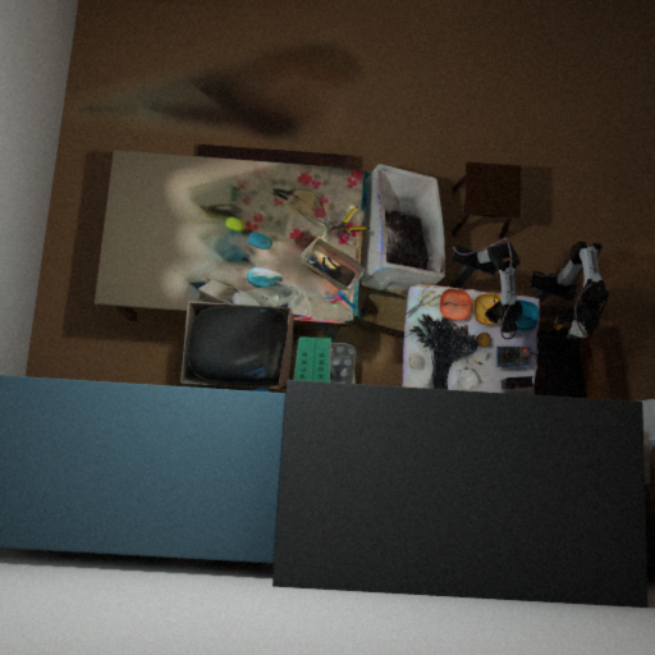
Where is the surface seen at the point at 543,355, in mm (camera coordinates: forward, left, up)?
(3838, -1091, -139)

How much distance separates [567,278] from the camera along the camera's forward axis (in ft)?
10.886

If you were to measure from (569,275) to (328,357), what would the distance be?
1.127 m

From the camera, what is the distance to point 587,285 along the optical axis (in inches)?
117.48

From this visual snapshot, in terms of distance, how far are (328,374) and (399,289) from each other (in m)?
0.605

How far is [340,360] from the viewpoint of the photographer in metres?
3.729

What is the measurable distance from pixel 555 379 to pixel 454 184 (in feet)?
3.866

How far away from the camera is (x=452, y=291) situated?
3.498 m

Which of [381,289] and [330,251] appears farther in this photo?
[381,289]

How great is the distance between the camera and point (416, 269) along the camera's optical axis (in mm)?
3569

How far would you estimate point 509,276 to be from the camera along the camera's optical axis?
3.122m

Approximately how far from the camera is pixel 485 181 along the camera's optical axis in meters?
3.827

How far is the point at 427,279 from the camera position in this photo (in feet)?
11.919

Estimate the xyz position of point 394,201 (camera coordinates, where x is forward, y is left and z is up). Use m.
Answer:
(3.951, -0.350, 0.656)

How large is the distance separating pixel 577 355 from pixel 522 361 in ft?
1.970

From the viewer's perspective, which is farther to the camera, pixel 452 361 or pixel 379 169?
pixel 379 169

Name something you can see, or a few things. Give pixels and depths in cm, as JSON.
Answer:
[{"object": "black cables", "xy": [398, 228], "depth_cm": 381.7}, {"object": "open carton", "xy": [351, 269], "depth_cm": 349.9}, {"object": "stool", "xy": [504, 197], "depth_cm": 381.4}]
